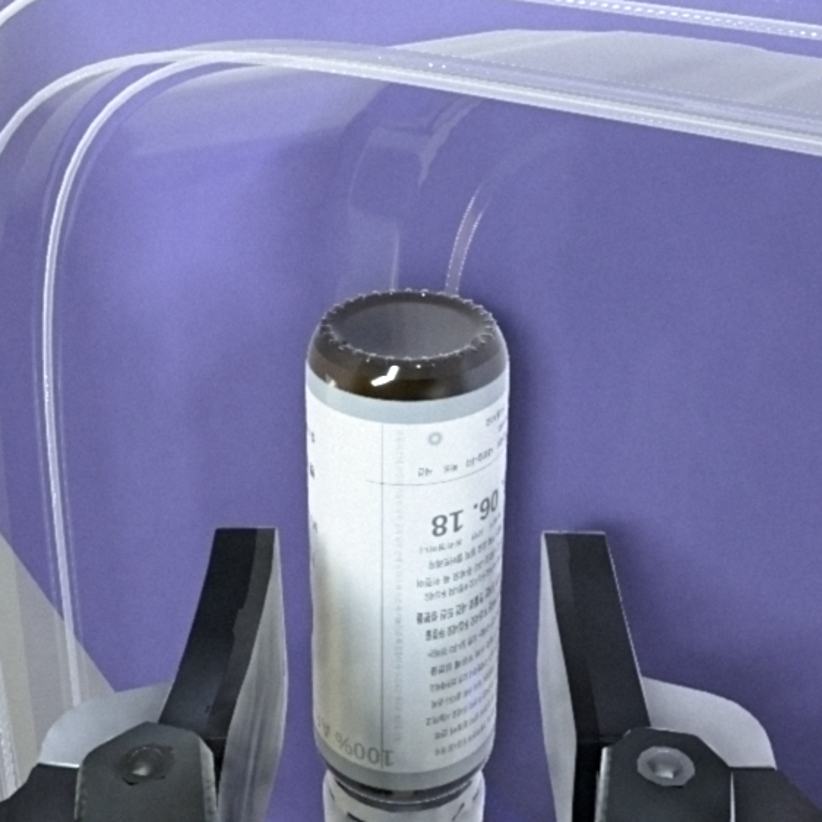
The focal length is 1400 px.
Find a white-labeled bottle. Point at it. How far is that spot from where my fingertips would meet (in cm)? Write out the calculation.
Where the fingertips would meet: pixel (416, 597), depth ≈ 16.9 cm
White-labeled bottle: pixel (370, 579), depth ≈ 16.4 cm
Ahead = object depth − fingertip depth = 16.4 − 16.9 = -0.5 cm
Right of the fingertips ≈ -0.5 cm
Down from the fingertips ≈ -0.3 cm
Distance = √(ahead² + right² + down²) = √((-0.5)² + (-0.5)² + (-0.3)²) = 0.8 cm
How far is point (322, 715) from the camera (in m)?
0.179
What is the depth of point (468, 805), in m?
0.185
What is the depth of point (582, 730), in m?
0.131
